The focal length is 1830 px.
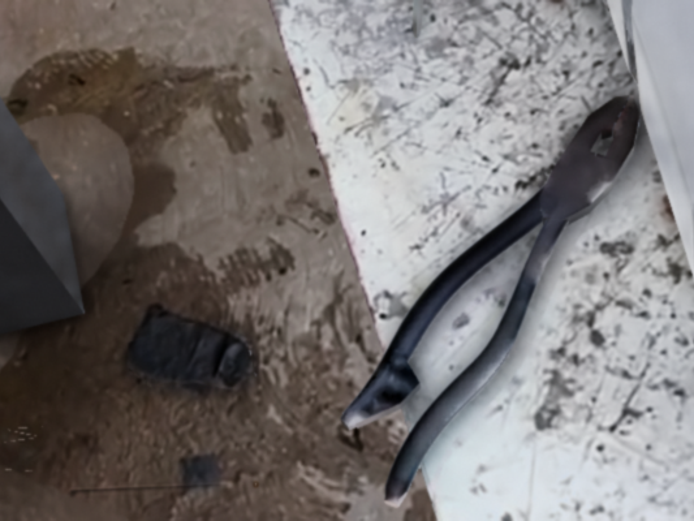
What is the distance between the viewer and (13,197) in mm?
1568

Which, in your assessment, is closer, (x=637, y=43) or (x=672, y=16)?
(x=672, y=16)

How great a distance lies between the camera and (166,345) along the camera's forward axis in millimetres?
1768

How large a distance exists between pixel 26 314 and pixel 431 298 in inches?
35.75

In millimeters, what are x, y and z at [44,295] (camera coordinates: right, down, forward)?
(-284, 32, 1718)

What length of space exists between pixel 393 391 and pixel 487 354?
50 millimetres

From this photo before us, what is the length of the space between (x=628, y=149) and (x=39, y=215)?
852 millimetres

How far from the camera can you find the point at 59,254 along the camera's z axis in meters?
1.722

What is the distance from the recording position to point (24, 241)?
5.239ft

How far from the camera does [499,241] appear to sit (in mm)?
922

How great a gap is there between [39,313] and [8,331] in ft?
0.154

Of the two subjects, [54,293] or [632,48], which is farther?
[54,293]

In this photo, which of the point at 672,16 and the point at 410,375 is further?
the point at 410,375

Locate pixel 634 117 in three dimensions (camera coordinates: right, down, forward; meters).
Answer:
(0.147, -0.073, 0.938)

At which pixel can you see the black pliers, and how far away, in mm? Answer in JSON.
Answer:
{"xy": [576, 176], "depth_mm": 929}

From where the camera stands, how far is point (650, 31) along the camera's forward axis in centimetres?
73.9

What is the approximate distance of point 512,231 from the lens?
3.028 feet

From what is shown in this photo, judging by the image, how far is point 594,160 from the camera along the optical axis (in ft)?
3.056
